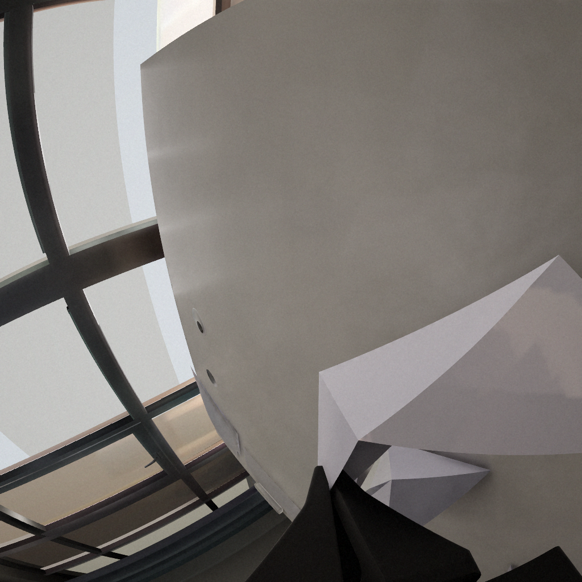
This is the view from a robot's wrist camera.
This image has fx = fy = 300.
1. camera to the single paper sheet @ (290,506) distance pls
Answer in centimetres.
67.7cm.
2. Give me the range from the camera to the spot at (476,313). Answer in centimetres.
7.2cm.
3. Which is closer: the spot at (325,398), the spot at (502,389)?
The spot at (502,389).
